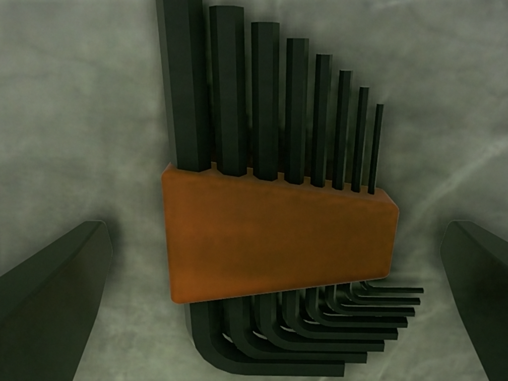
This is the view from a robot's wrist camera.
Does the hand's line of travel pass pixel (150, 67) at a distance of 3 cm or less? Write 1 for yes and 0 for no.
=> 0
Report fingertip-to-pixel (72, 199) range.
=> That's about 4.9 cm.
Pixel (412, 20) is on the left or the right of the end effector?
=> I'm going with right.
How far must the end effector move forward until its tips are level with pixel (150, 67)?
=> I'd say 1.2 cm.
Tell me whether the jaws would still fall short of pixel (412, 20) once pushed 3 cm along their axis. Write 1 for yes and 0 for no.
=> 0
